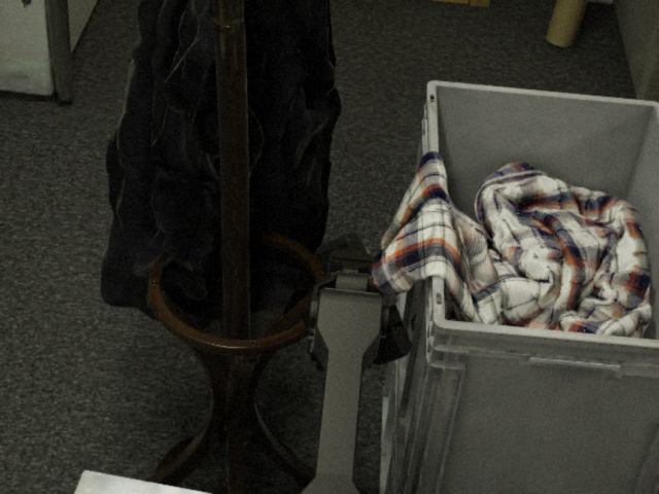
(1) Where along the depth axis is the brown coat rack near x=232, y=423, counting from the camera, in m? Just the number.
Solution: 2.06
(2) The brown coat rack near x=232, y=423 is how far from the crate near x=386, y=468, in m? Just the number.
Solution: 0.42
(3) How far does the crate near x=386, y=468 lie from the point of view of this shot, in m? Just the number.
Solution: 2.36
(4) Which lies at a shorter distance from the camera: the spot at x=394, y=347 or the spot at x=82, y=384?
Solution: spot at x=394, y=347
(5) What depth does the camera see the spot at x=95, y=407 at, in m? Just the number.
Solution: 2.46
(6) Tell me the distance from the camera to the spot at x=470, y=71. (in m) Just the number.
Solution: 3.52
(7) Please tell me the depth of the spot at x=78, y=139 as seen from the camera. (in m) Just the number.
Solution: 3.13
